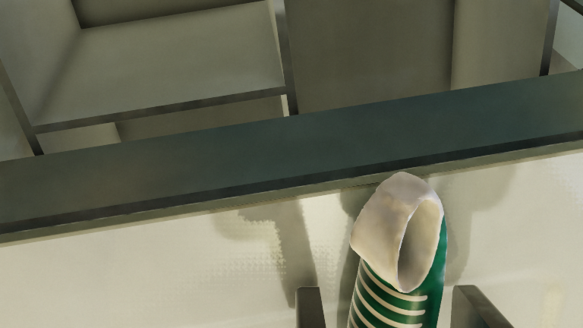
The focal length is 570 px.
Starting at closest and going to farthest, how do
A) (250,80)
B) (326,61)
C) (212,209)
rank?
(212,209), (250,80), (326,61)

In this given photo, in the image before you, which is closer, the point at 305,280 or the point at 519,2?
the point at 305,280

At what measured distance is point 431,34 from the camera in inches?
10.13

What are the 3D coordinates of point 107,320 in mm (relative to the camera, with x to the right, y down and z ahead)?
(-53, 45, 164)

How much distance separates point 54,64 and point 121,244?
87mm

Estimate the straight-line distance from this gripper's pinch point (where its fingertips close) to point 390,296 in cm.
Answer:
2.7

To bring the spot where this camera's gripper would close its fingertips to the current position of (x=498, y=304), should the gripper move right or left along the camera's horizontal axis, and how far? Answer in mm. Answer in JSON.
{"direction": "right", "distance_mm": 39}

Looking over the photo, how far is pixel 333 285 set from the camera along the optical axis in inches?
6.54

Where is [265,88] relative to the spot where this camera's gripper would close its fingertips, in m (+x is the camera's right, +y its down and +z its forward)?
(-0.035, -0.068, 0.010)

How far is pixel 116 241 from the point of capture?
147 millimetres

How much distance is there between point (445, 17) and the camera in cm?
25.3

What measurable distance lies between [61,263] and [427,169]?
0.10 m

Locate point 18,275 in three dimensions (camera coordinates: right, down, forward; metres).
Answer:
(-0.072, 0.030, 0.150)

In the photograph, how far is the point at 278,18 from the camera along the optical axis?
16.3 cm

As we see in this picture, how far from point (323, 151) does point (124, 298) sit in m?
0.07

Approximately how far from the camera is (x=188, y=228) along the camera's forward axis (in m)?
0.15

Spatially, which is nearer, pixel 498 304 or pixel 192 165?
pixel 192 165

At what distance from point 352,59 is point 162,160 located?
0.13m

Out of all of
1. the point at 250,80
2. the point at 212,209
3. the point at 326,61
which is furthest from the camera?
the point at 326,61

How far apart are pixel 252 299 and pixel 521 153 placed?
0.09 meters

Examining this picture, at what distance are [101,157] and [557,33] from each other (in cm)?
15.6

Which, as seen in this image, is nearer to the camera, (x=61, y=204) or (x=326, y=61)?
(x=61, y=204)

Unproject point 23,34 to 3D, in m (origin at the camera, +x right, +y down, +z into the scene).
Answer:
(-0.085, -0.041, 0.180)

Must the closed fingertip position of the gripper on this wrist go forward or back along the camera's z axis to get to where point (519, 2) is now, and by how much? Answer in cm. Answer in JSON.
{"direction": "forward", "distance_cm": 2.3}

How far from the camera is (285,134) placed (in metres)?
0.16

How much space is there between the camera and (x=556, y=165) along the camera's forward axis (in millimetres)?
149

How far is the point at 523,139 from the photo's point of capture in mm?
148
